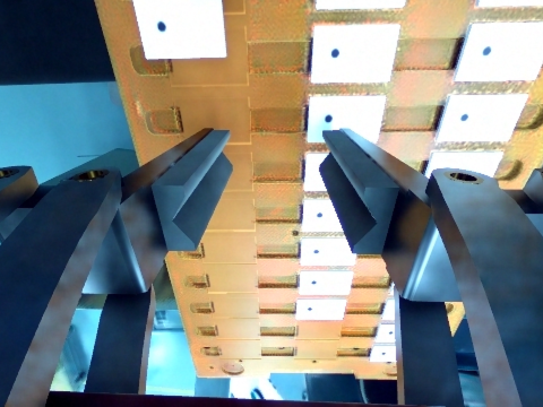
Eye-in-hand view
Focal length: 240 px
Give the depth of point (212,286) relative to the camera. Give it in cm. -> Approximately 17.3 cm
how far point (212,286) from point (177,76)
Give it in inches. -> Approximately 5.2 in
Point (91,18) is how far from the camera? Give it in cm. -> Approximately 42.1 cm
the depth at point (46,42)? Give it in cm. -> Approximately 34.5 cm
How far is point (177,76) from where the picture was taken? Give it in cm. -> Approximately 11.1 cm
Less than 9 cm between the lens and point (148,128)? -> No
